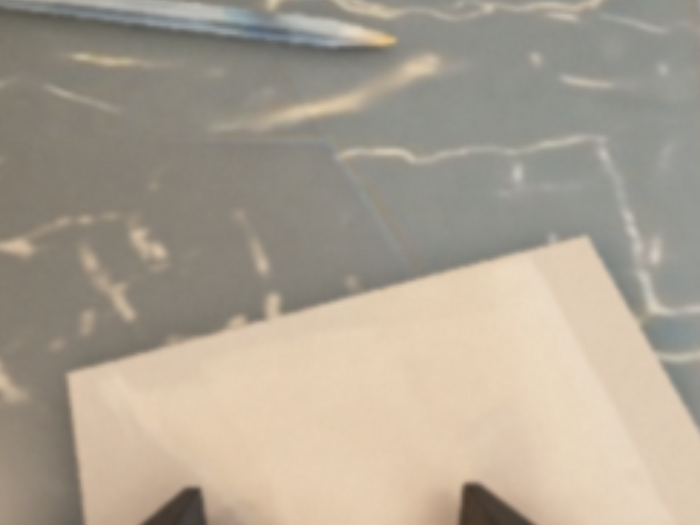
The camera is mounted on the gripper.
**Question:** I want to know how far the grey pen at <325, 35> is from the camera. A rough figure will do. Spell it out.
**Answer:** Nineteen centimetres

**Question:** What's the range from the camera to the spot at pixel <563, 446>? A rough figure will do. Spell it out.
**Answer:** Twelve centimetres

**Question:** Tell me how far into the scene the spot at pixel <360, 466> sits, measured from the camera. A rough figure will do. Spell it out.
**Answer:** Twelve centimetres

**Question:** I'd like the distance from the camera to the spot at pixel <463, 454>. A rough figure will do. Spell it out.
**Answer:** Twelve centimetres

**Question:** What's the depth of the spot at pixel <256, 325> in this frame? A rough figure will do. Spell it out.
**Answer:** Thirteen centimetres

